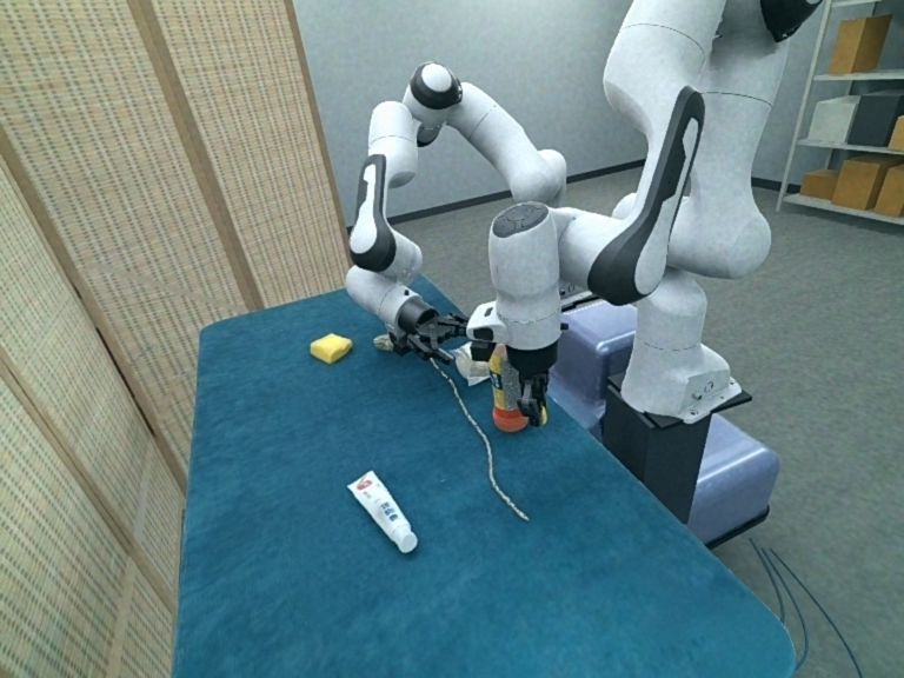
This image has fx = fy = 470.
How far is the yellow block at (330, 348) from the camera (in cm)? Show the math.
Real span ≈ 9.9 cm
Edge pixels: (315, 356), (349, 339)
Span in pixels = √((349 − 315)² + (356 − 339)²) = 38 px
Depth = focal length × real span / span in pixels = 470 × 9.9 / 38 = 122.4 cm
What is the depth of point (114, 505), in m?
1.211
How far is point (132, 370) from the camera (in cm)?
153.5
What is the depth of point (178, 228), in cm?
152.1
